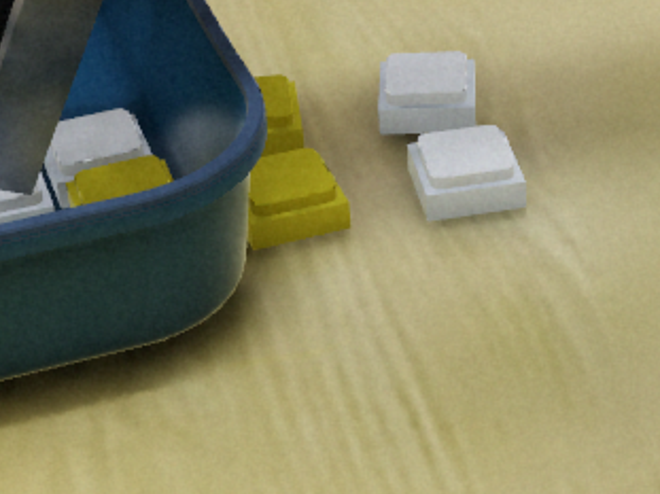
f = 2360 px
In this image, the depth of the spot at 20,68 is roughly 0.679 metres.
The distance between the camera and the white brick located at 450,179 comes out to 0.718 metres.
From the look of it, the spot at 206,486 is 0.626 metres from the camera.
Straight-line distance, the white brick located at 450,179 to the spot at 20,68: 0.134 metres.
